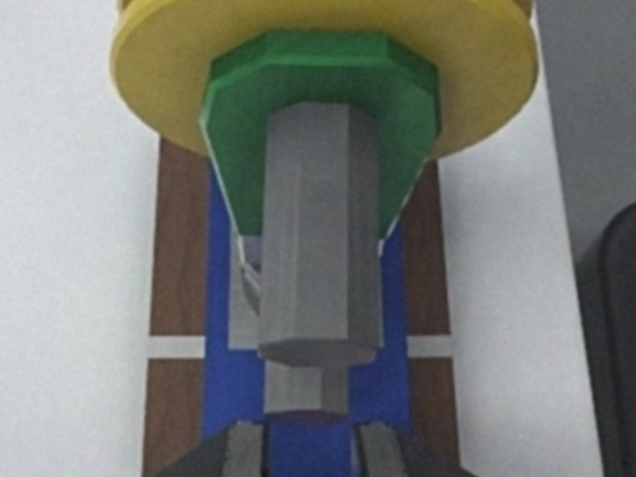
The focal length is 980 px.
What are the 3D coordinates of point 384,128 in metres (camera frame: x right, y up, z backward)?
(0.009, 0.014, -0.127)

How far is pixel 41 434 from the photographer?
0.911 ft

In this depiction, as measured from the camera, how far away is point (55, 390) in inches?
11.11

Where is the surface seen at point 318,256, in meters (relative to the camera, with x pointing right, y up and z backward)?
(0.000, -0.002, -0.113)

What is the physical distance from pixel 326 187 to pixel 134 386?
18.3cm

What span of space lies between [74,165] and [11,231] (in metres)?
0.028

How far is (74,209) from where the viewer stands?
30.1cm

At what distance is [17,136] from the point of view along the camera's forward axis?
30.9cm

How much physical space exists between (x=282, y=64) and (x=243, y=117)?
15 millimetres

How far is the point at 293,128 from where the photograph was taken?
0.119m

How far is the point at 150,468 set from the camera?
0.260 metres

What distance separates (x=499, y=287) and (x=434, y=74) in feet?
0.615

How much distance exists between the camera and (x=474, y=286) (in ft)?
0.977

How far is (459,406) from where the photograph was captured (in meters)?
0.285
